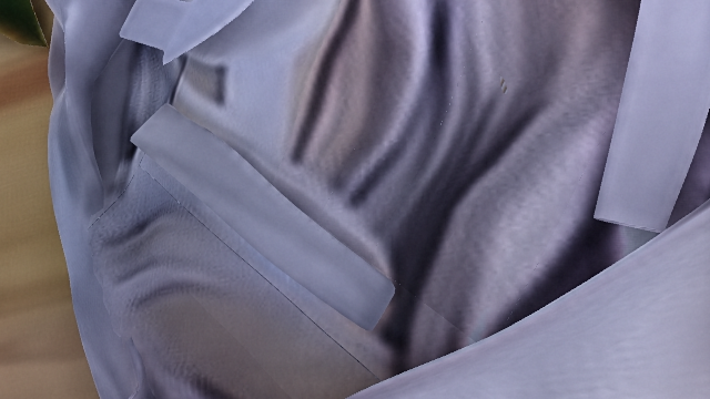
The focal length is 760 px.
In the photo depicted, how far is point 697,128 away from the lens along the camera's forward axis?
15.9cm

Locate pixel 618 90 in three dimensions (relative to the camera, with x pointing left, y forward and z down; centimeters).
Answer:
(-6.0, 17.2, -2.5)

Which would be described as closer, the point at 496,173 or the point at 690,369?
the point at 690,369

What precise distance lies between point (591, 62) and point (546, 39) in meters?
0.01

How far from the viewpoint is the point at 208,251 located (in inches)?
8.28

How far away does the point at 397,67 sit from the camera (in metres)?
0.19

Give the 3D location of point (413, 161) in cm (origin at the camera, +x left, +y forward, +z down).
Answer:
(-1.5, 18.9, -1.0)

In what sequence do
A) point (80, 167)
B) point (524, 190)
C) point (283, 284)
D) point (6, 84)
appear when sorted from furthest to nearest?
point (6, 84) → point (80, 167) → point (283, 284) → point (524, 190)

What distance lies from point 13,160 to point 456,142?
9.32 inches

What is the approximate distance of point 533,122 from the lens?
0.567 feet

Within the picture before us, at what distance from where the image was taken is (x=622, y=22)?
178 mm

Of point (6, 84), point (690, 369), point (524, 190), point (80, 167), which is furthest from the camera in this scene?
point (6, 84)

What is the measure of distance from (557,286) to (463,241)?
22 millimetres

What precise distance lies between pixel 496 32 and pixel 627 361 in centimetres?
8.4

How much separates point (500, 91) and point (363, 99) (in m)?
0.04

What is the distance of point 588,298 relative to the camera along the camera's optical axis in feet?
0.48

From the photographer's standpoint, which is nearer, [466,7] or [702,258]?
[702,258]

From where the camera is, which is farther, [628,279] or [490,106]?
[490,106]

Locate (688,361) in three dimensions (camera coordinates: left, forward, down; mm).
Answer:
(-61, 139, 30)

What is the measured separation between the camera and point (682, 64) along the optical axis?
162 millimetres

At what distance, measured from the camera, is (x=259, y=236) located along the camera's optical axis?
0.20 m

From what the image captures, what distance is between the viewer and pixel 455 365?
0.15 m
